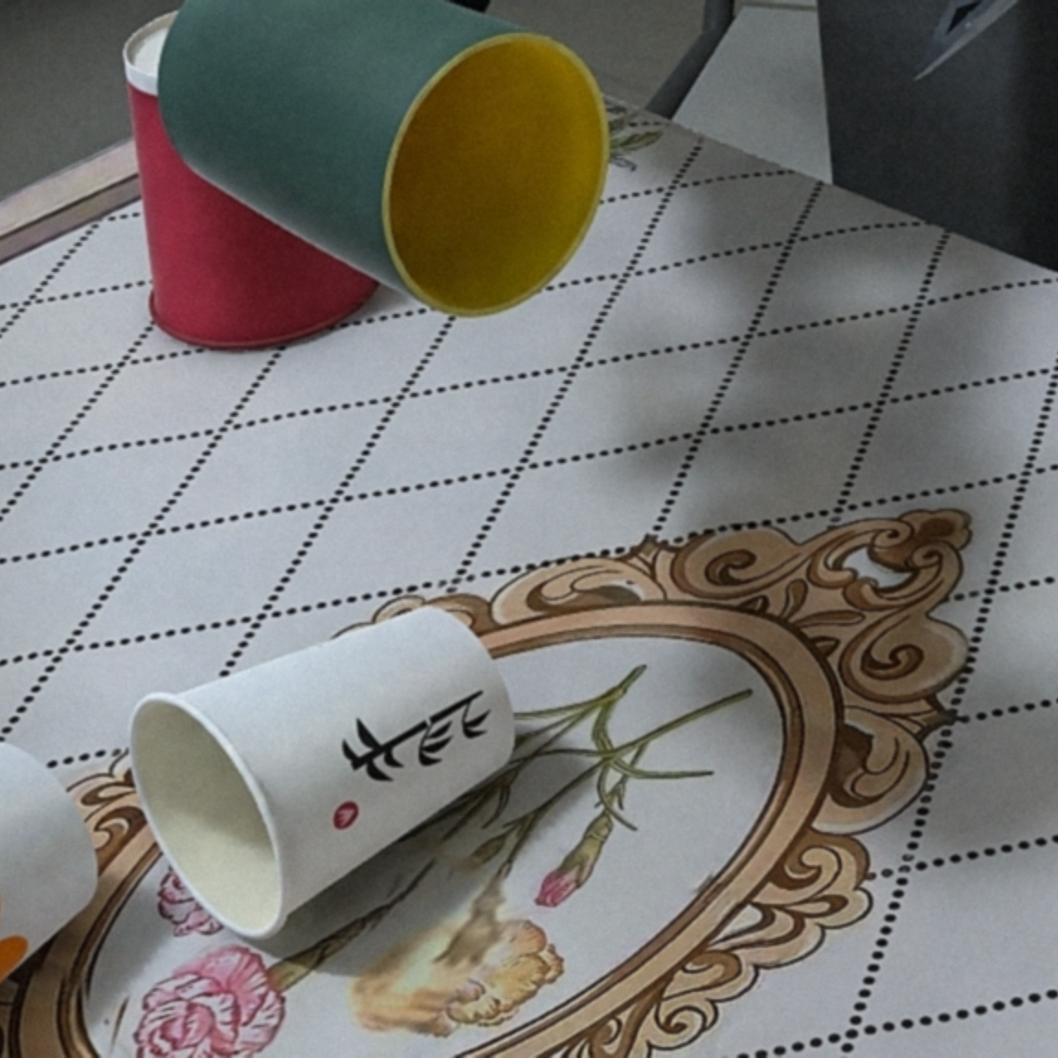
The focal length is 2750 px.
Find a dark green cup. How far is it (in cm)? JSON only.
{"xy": [287, 122], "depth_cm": 66.4}
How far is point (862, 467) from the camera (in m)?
0.92
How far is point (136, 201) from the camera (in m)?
1.12
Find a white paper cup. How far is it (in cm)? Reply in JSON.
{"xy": [362, 731], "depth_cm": 74.9}
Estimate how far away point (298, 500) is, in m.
0.94
